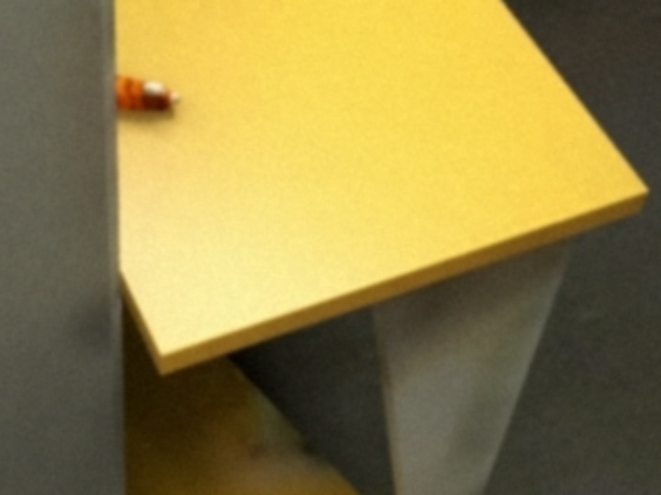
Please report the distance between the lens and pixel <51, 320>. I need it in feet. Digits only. 3.8
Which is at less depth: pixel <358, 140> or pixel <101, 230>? pixel <101, 230>
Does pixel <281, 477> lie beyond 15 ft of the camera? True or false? false
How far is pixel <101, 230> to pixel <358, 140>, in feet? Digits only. 1.0
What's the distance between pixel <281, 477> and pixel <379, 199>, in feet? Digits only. 2.2
